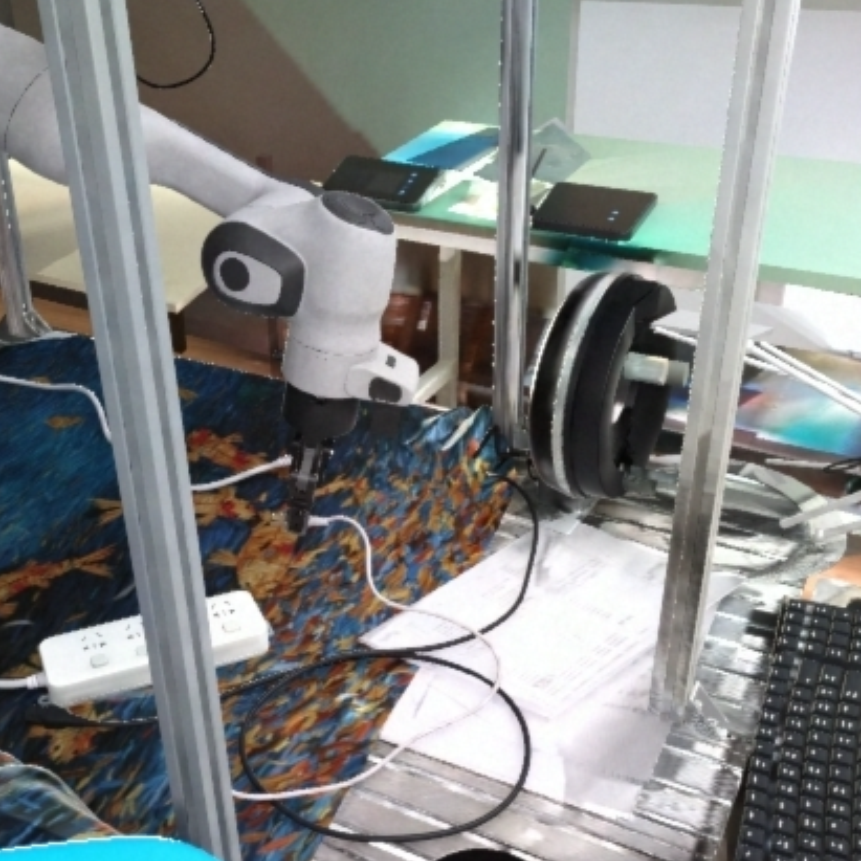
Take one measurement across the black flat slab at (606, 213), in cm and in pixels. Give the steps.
Physical size ≈ 19.3 cm
Endpoints: (538, 205), (646, 218)
Size in pixels = √((646 - 538)² + (218 - 205)²) = 109 px
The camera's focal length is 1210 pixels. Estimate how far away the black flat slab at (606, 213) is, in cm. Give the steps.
Distance from the camera = focal length · physical size / size in pixels = 1210 · 19.3 / 109 = 214.2 cm
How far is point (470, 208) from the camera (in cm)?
226.6
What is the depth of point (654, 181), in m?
2.356
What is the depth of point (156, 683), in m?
0.761
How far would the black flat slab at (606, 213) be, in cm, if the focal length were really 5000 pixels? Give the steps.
Distance from the camera = focal length · physical size / size in pixels = 5000 · 19.3 / 109 = 885.3 cm
